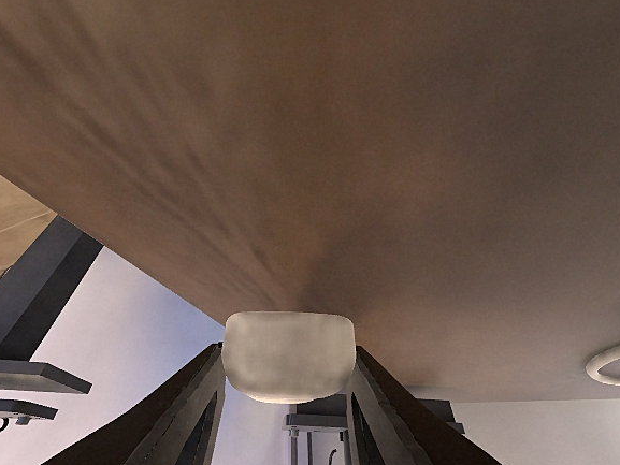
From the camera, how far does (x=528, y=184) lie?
96 mm

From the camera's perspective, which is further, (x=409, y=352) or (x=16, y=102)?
(x=409, y=352)

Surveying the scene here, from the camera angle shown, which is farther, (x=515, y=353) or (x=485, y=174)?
(x=515, y=353)

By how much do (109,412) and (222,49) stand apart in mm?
936

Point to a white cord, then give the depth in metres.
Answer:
(611, 357), 0.217 metres

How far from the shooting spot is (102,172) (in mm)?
91

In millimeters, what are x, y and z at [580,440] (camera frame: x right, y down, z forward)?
(483, 375, 492)

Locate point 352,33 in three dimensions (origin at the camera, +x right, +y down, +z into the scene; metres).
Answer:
(0.010, -0.046, 0.063)

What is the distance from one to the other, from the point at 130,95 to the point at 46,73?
0.020 metres

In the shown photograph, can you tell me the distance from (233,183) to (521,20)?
0.087 meters

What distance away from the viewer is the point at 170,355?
69.5 centimetres

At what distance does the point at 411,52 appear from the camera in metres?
0.066

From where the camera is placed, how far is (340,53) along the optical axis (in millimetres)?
66

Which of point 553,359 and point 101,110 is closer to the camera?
point 101,110

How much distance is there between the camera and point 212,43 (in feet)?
0.208

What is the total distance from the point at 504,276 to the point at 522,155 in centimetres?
7.9

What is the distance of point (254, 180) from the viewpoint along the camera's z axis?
0.094m

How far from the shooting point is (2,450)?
709 mm
